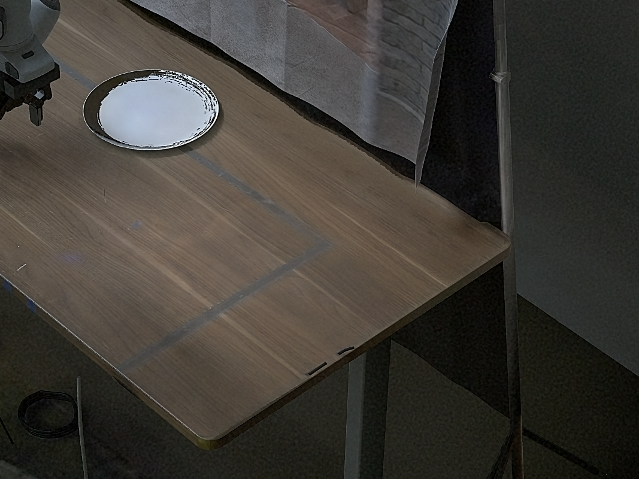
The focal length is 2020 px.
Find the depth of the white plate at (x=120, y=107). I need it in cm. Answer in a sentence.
That's 392 cm.
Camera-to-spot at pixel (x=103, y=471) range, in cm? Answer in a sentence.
The depth is 437 cm.
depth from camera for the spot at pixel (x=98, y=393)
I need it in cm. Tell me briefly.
455 cm or so.
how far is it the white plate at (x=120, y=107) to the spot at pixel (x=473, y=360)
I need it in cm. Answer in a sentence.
I'd say 85 cm.
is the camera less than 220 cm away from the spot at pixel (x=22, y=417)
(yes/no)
no
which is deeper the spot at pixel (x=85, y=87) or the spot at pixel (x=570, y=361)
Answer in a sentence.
My answer is the spot at pixel (x=570, y=361).
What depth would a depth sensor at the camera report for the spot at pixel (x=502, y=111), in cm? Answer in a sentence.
Its depth is about 349 cm.
